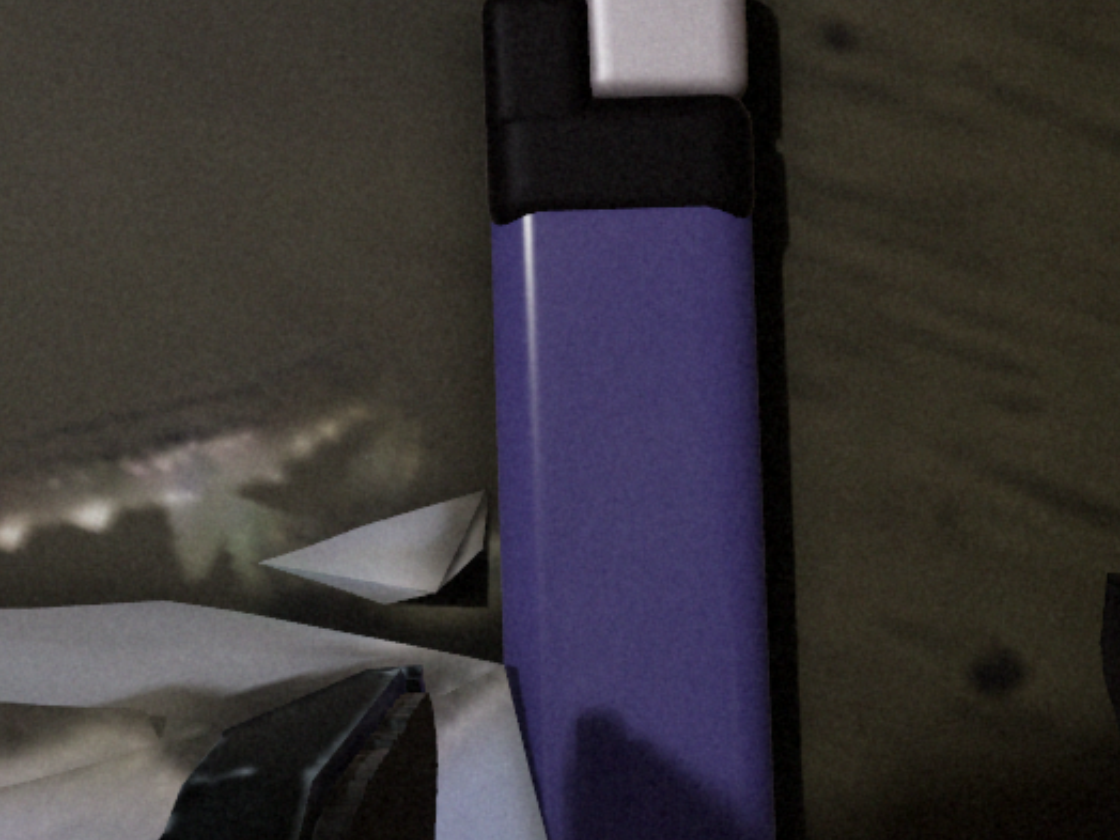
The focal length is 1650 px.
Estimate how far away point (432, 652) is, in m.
0.133
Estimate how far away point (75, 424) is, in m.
0.145
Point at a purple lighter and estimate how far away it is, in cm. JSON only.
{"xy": [642, 460], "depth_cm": 13.4}
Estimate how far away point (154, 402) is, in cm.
14.5
